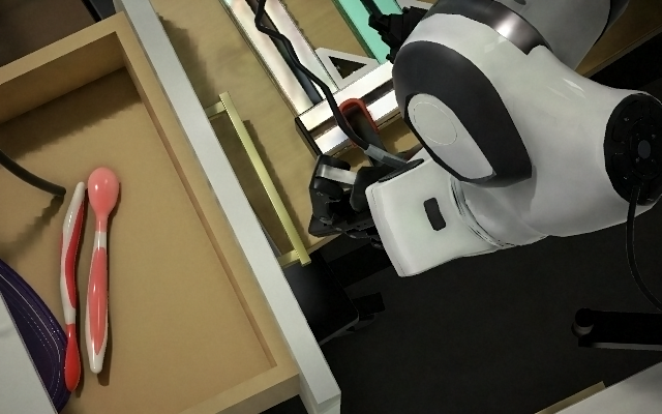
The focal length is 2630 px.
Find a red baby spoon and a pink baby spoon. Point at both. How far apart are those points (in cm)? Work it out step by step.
Red baby spoon: pixel (69, 224), depth ≈ 205.4 cm
Pink baby spoon: pixel (97, 316), depth ≈ 204.2 cm
Offset in the image plane ≈ 7.5 cm
Depth offset = 205.4 − 204.2 = 1.2 cm
Straight-line distance = √(offset in the image plane² + depth offset²) = √(7.5² + 1.2²) = 7.6 cm
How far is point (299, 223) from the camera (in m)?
2.069
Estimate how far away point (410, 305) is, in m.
2.777
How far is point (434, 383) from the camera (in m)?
2.760
